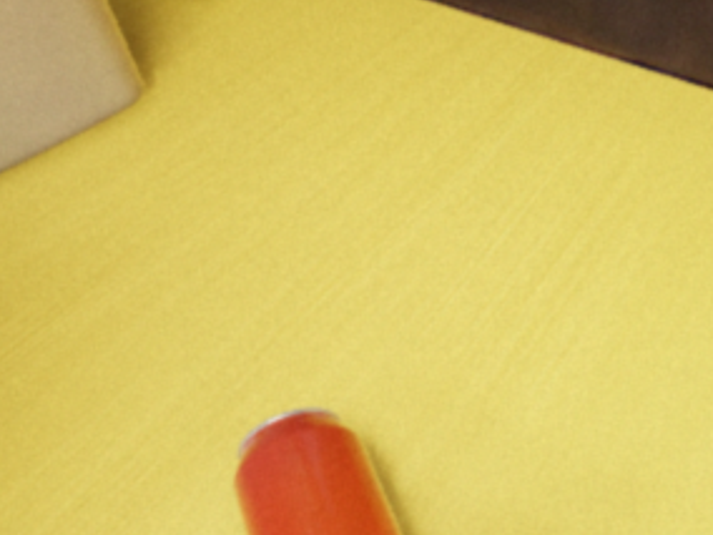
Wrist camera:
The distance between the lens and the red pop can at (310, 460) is 0.287 m.
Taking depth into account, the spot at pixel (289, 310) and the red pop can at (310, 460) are 0.163 m apart.
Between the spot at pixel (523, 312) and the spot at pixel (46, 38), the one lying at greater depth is the spot at pixel (46, 38).
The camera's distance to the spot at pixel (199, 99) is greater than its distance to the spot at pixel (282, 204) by 0.117 m.
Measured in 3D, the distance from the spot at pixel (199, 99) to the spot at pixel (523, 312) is 0.380 m.
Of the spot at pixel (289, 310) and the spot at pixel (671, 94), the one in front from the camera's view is the spot at pixel (289, 310).
